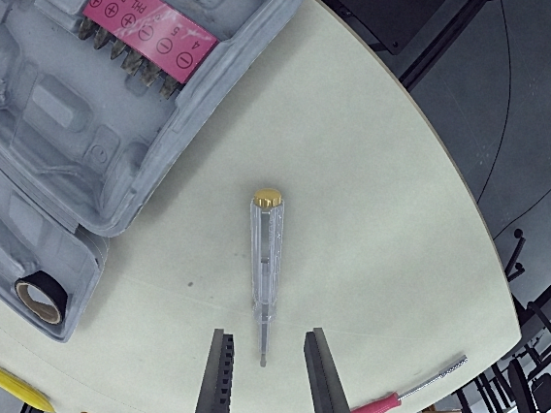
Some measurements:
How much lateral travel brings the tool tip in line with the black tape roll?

127mm to the left.

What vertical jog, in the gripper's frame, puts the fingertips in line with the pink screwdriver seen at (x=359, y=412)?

213mm down.

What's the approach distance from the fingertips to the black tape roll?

Approx. 27mm.

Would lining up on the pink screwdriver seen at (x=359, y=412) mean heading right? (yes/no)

Yes.

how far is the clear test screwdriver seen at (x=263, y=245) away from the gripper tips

Approx. 40mm.

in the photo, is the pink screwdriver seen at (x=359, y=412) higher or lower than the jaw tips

Lower.

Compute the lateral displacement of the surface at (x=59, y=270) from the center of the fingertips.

123mm to the left.

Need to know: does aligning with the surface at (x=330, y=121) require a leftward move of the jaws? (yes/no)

No.

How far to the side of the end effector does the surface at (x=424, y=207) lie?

78mm to the right.

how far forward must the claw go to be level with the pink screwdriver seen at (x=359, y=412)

Approx. 63mm.

